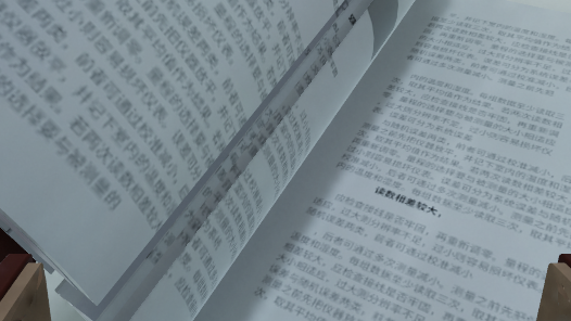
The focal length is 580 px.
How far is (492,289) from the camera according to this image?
20.9 cm

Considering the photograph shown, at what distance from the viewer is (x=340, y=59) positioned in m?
0.221

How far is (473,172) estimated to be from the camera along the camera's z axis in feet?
0.800

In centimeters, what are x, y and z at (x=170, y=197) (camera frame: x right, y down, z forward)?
(-2.9, 0.9, 14.4)

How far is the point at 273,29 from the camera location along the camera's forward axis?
0.169 meters

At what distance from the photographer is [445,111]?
0.268m

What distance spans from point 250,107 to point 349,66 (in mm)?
74

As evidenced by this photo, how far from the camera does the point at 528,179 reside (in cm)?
24.0

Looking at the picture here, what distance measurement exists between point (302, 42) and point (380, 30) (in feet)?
0.243

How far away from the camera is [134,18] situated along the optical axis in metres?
0.136

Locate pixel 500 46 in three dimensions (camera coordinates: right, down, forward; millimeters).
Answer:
(106, -56, 295)

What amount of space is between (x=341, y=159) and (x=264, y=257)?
5.8cm

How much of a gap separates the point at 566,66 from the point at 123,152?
0.754ft

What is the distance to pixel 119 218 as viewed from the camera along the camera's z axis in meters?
0.131

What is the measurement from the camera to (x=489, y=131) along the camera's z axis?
0.848 feet

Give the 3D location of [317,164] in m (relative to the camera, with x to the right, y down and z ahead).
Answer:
(0.013, 0.002, 0.254)

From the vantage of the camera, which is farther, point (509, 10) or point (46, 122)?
point (509, 10)

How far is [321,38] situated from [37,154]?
12.7 centimetres

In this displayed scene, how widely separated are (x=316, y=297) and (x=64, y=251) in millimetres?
112
